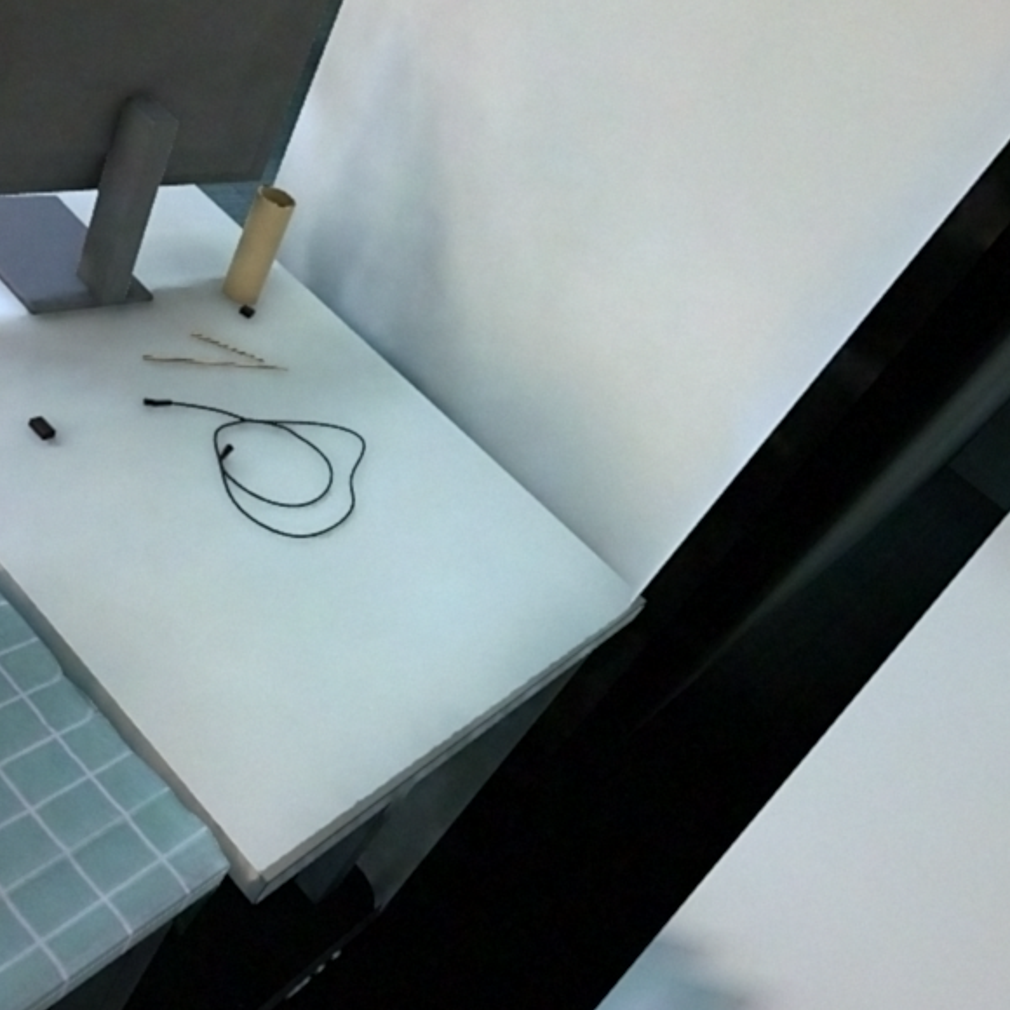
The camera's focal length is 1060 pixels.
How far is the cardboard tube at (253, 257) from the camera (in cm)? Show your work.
True size ~ 14.2 cm
Endpoints: (237, 302), (280, 188)
Size in pixels = sqrt((280 - 237)**2 + (302 - 188)**2) = 122 px
Depth = focal length * true size / size in pixels = 1060 * 14.2 / 122 = 123.4 cm
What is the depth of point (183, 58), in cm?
104.2
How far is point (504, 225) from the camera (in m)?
1.21
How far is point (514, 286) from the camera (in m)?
1.22
